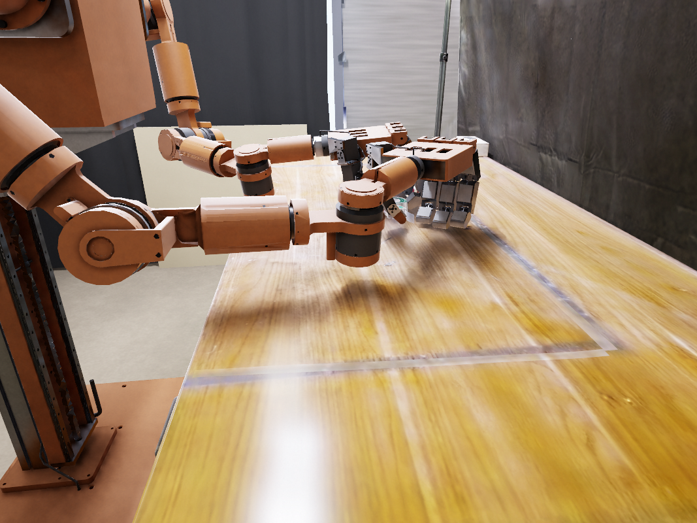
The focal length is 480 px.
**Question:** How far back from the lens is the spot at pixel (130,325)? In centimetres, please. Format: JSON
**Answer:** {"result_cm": 234.3}

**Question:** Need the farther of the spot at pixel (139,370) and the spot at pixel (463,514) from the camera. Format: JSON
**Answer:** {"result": "spot at pixel (139,370)"}

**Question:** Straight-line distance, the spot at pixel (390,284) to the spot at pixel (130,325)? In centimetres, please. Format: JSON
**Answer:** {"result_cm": 198.3}

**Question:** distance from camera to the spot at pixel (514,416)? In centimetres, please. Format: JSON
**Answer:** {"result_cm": 44.5}

